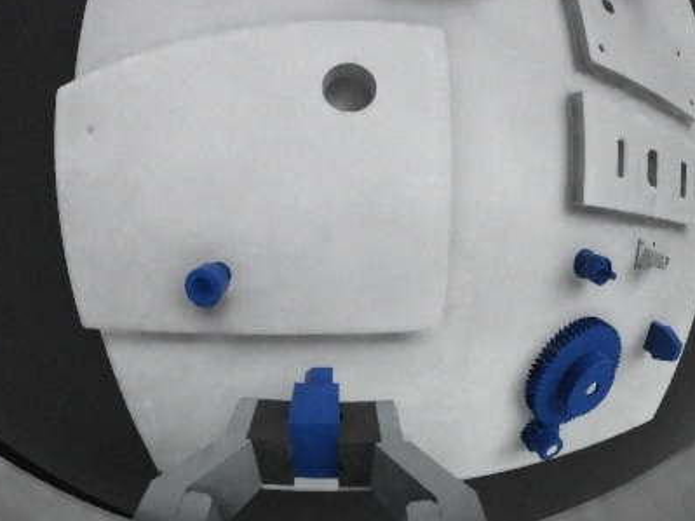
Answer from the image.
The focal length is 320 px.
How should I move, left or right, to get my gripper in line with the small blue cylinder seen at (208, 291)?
For the small blue cylinder seen at (208, 291), it's left.
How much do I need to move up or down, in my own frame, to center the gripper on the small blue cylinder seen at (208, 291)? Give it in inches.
Looks like 1.1 inches up.
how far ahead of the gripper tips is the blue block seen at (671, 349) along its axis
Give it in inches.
Roughly 0.8 inches ahead of the tips.
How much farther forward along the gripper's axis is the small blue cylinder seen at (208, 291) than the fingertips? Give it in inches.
0.8 inches forward.
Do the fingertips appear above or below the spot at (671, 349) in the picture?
In the picture, the fingertips are below the spot at (671, 349).
